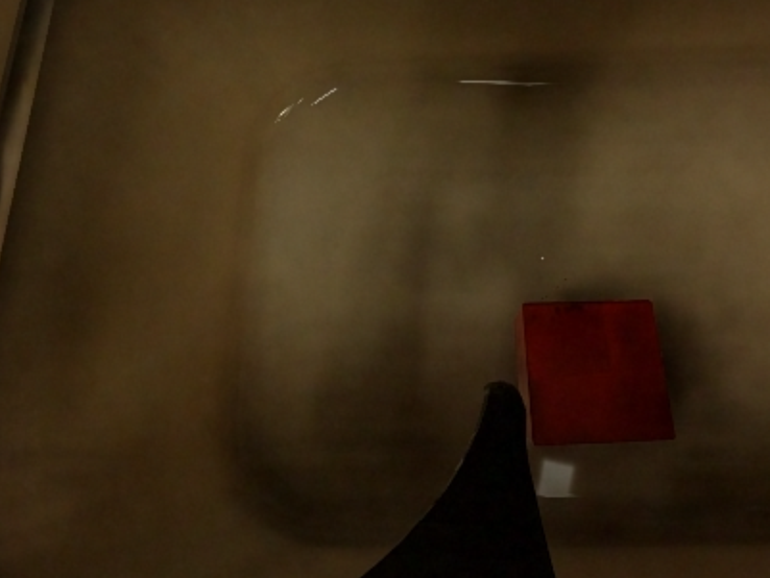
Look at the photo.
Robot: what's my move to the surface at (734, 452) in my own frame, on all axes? right by 72 millimetres / down by 81 millimetres / forward by 87 millimetres
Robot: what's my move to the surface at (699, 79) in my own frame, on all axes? right by 78 millimetres / up by 72 millimetres / forward by 183 millimetres
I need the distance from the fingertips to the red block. ~71 millimetres
